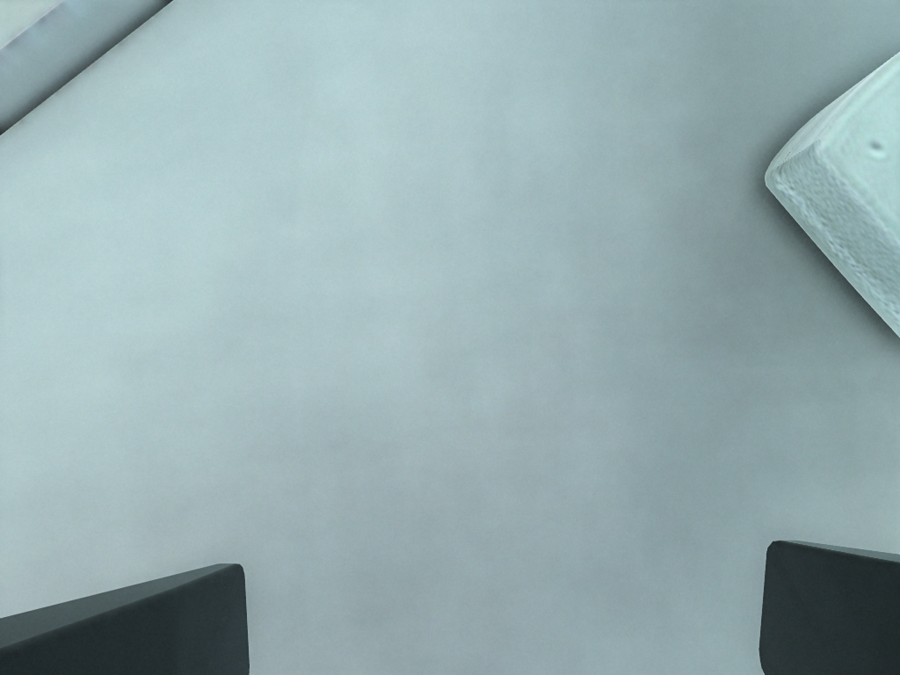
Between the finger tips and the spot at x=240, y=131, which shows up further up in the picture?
The spot at x=240, y=131
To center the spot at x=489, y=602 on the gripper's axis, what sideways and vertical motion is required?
Right 0.2 centimeters, down 2.6 centimeters
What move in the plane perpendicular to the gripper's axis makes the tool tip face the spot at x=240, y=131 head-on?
Left 4.6 centimeters, up 6.1 centimeters
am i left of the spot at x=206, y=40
No
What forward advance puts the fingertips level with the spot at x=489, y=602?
4.3 centimeters
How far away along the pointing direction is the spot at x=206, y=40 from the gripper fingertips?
6.8 centimeters
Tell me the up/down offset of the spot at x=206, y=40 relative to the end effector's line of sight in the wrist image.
Up 7.9 centimeters
